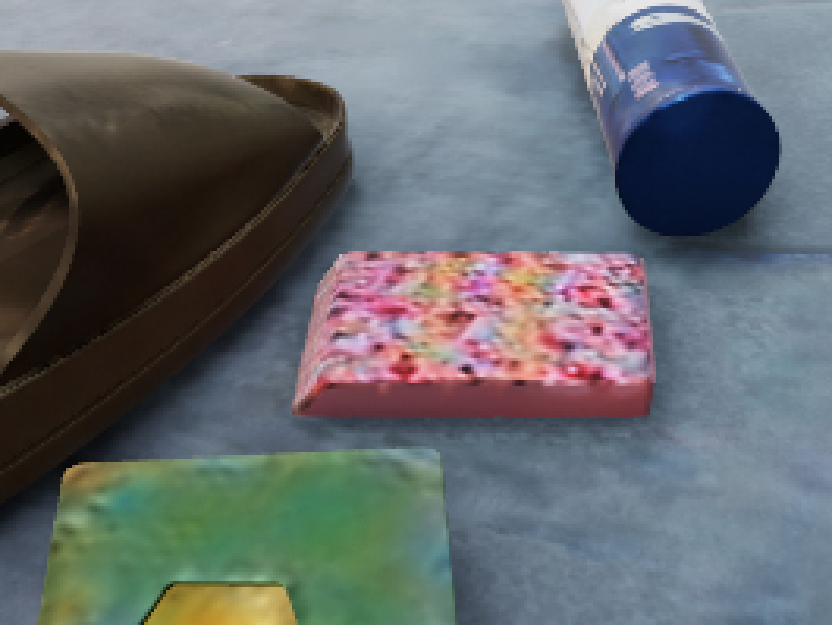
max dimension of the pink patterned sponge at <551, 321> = 10 cm
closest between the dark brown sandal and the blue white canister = the dark brown sandal
